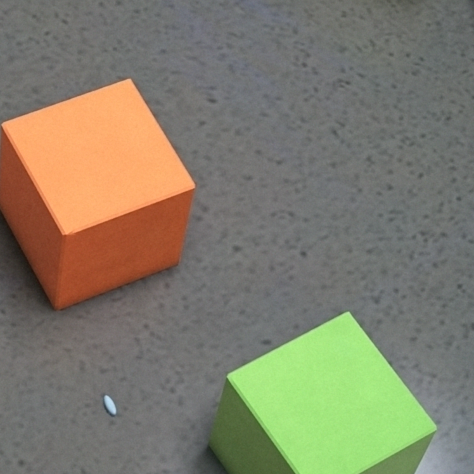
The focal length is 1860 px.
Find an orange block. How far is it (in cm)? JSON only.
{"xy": [91, 197], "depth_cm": 70.7}
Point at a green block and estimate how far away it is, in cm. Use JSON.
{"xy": [319, 429], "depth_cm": 66.2}
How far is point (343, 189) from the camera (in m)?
0.790
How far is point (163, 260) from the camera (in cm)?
75.2
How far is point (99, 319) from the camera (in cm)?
74.5
